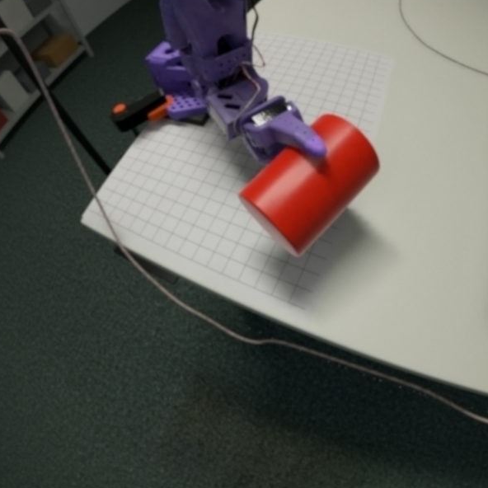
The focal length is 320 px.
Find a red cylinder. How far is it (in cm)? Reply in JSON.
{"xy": [288, 194], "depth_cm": 20.9}
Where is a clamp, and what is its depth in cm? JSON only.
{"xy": [128, 120], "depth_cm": 38.1}
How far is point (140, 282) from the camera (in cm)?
110.5
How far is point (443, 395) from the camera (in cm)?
74.4
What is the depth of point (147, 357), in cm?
96.9
